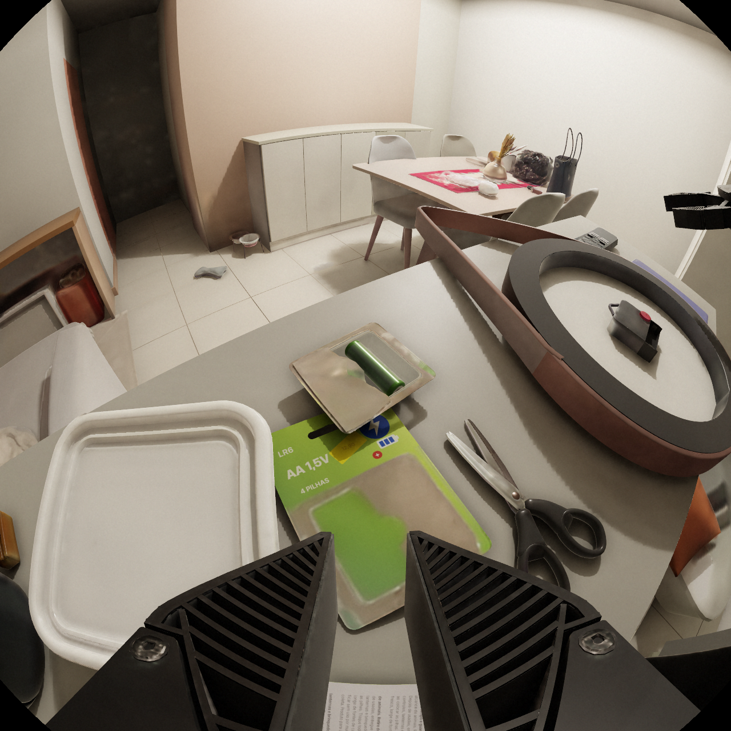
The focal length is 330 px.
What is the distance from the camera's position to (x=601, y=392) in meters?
0.179

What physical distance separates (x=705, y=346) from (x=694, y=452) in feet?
0.667

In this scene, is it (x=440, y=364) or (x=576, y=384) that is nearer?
(x=576, y=384)

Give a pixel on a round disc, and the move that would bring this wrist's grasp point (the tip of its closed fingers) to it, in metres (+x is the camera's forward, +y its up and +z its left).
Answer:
(644, 385), offset (0.144, 0.036, -0.238)

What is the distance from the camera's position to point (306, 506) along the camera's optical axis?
162 millimetres

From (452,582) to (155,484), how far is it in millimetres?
128

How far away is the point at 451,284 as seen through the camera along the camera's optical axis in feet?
1.032

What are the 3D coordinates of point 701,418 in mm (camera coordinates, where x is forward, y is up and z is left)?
(189, -48, -306)

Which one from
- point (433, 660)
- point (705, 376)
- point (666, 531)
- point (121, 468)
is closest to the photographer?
point (433, 660)

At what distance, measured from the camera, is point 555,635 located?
1.17 inches

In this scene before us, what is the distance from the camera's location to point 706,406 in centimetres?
19.8

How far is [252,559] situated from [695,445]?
279 mm

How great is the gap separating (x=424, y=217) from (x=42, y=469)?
460 millimetres

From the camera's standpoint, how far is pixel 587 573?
5.33 inches

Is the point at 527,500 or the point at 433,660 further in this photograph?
the point at 527,500

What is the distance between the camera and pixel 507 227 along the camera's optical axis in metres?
0.382

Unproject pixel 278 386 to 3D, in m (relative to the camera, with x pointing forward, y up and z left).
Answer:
(0.221, -0.014, 0.059)

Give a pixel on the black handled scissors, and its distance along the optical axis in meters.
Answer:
(526,547), 0.144 meters

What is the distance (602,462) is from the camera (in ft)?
0.607
